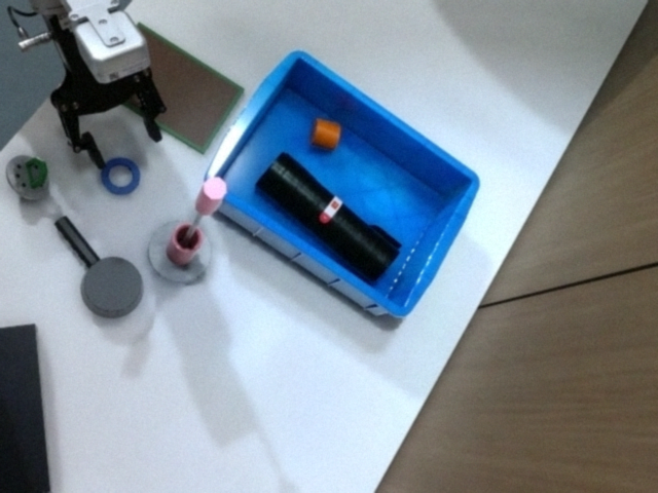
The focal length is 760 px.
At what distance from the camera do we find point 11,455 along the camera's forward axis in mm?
658

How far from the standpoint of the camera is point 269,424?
76.1 cm

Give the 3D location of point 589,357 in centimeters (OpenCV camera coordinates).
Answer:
(20.1, 8.6, 58.4)

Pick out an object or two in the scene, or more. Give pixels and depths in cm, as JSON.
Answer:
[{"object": "orange octagonal sleeve", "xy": [324, 130], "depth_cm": 80.4}, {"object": "ring", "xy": [105, 182], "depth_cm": 75.2}, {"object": "black roll", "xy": [361, 245], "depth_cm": 77.5}, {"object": "holder", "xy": [162, 260], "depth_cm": 74.9}, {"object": "pan", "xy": [116, 287], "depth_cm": 71.6}, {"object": "rod", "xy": [207, 198], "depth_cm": 53.3}]

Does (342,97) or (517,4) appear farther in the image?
(517,4)

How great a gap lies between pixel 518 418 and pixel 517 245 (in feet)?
0.957

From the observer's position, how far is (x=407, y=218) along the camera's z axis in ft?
2.767

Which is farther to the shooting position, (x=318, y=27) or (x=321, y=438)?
(x=318, y=27)

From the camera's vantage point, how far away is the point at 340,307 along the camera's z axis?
80.6 cm

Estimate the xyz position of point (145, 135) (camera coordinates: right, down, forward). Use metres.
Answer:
(-0.189, -0.115, 0.781)

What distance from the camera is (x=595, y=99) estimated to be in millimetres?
952

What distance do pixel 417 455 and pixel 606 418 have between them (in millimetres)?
266

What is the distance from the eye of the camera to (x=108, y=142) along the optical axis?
768mm

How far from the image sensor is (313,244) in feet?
2.643

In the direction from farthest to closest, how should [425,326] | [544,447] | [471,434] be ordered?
[425,326]
[471,434]
[544,447]

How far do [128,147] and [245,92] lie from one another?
5.52 inches

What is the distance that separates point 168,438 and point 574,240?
440 mm

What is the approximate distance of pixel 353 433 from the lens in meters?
0.783
